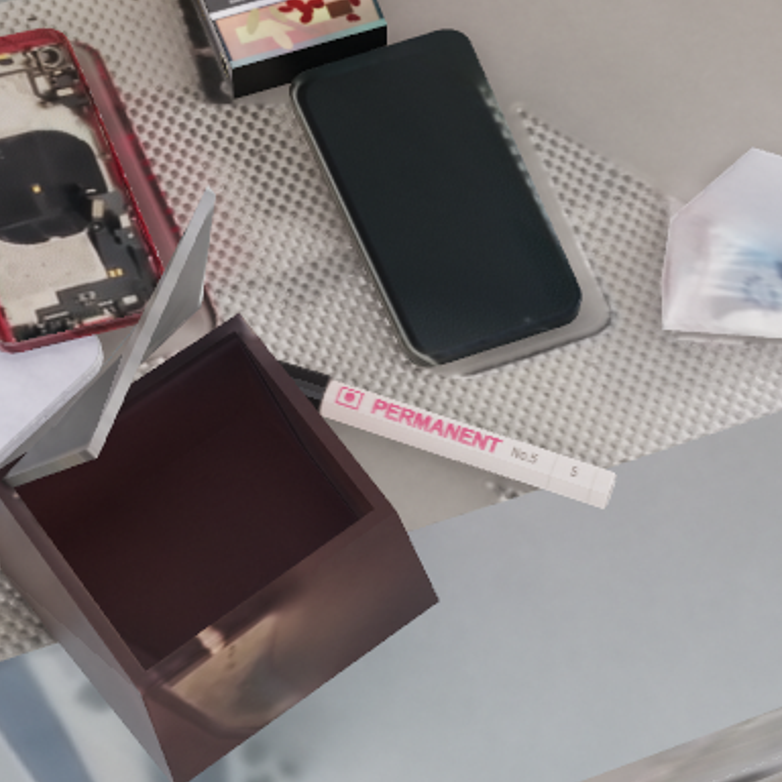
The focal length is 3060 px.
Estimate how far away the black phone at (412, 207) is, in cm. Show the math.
Physical size ≈ 8.1 cm
Endpoints: (349, 236), (523, 158)
Apparent size = √((523 − 349)² + (236 − 158)²) = 191 px
Distance = focal length × physical size ÷ apparent size = 3060 × 8.1 ÷ 191 = 129.8 cm
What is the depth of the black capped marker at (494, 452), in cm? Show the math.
Physical size ≈ 12.0 cm
Endpoints: (321, 394), (611, 492)
Apparent size = √((611 − 321)² + (492 − 394)²) = 306 px
Distance = focal length × physical size ÷ apparent size = 3060 × 12.0 ÷ 306 = 120.0 cm
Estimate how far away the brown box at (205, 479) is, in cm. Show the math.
Physical size ≈ 12.9 cm
Endpoints: (28, 606), (311, 403)
Apparent size = √((311 − 28)² + (606 − 403)²) = 348 px
Distance = focal length × physical size ÷ apparent size = 3060 × 12.9 ÷ 348 = 113.4 cm
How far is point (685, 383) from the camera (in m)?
1.240
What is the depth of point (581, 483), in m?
1.192
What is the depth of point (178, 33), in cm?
132.0
